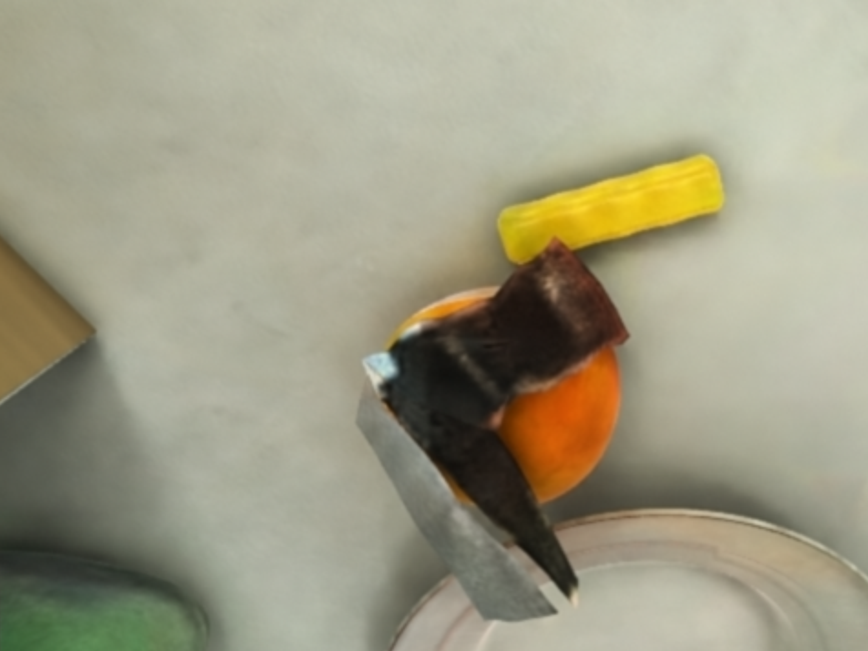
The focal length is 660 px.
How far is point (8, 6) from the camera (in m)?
0.149
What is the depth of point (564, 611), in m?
0.204
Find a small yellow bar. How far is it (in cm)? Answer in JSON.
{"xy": [628, 208], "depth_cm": 15.3}
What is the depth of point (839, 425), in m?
0.187
